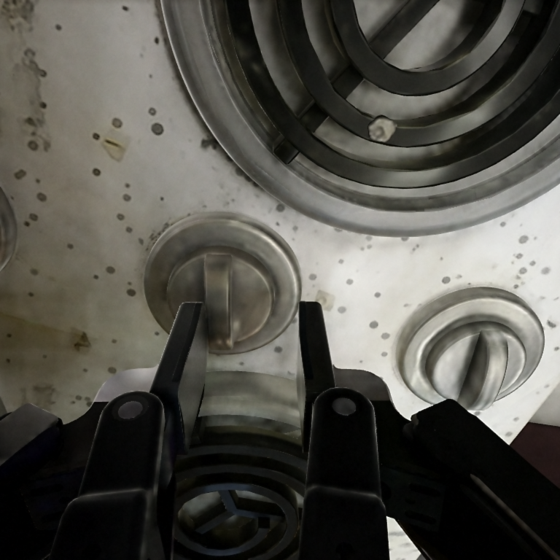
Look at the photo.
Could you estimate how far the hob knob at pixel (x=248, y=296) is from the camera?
0.139 m

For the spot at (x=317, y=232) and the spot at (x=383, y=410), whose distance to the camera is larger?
the spot at (x=317, y=232)

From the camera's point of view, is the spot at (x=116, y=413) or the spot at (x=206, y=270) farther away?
the spot at (x=206, y=270)

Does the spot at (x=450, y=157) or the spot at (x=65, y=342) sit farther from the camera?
the spot at (x=65, y=342)

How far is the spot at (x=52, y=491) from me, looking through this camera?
0.079 m

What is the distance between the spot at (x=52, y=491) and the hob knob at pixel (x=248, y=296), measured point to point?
0.076 m

